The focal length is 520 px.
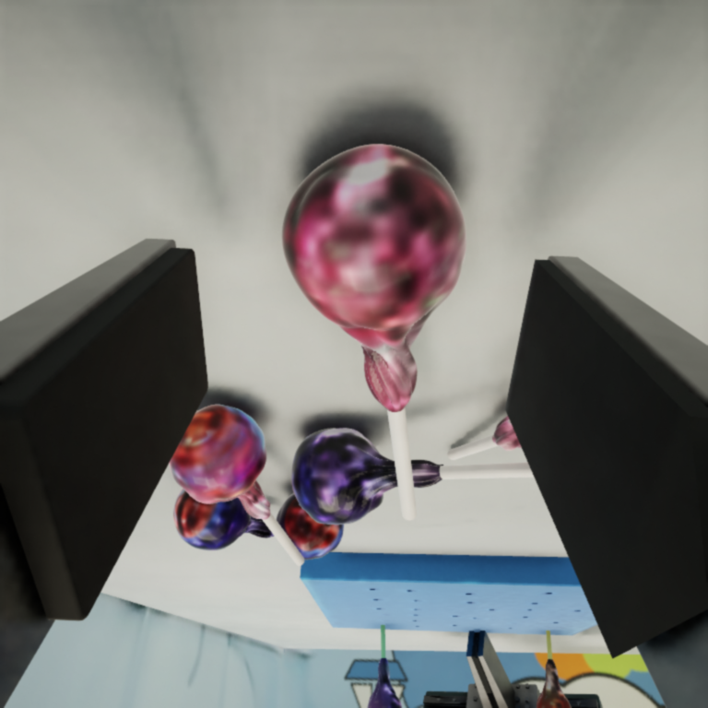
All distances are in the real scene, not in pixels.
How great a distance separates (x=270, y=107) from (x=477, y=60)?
0.03 m

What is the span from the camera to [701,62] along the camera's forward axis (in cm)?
6.9

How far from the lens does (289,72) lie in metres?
0.07

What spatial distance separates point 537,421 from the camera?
0.07 meters

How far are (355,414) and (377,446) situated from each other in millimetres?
24

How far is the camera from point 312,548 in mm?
190

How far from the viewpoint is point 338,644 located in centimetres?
70.0

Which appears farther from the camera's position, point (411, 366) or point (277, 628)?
point (277, 628)

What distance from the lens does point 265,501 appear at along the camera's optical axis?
165 millimetres

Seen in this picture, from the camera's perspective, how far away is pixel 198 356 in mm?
76

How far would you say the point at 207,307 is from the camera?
0.381 ft

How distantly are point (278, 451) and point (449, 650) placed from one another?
658 millimetres

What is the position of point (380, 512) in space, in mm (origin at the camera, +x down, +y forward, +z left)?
(70, 230, -12)

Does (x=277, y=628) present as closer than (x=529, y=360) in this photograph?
No

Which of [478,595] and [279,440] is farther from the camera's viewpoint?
[478,595]

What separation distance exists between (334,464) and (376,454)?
0.01 metres

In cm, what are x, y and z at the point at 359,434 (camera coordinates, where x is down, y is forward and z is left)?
(2.4, 15.8, -0.2)

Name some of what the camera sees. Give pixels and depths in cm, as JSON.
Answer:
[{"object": "blue block", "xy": [505, 591], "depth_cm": 29.0}, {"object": "purple lollipop", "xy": [347, 458], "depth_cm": 14.6}, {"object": "red lollipop", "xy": [558, 700], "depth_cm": 38.0}, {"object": "pink lollipop", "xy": [371, 257], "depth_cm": 6.8}]
